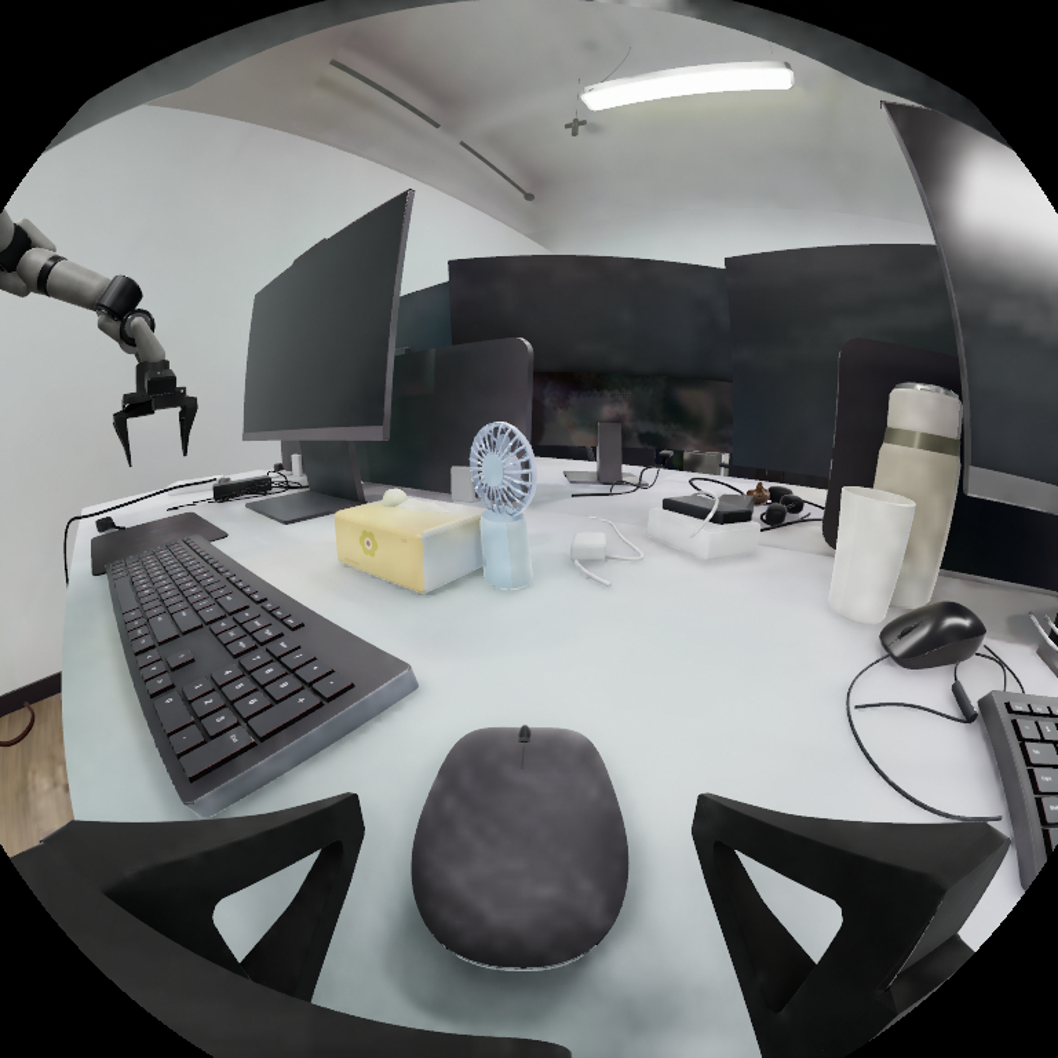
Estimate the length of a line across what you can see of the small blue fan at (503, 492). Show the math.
Physical span ≈ 13.8 cm
Endpoints: (503, 421), (503, 589)
Apparent span = 589 - 421 = 168 px
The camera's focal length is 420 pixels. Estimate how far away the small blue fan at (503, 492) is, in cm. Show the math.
Depth = focal length · physical span / apparent span = 420 · 13.8 / 168 = 34.5 cm
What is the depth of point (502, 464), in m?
0.315
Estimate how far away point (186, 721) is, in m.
0.140
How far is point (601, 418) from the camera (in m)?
0.806
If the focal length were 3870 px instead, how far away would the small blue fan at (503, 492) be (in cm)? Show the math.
Depth = focal length · physical span / apparent span = 3870 · 13.8 / 168 = 317.9 cm
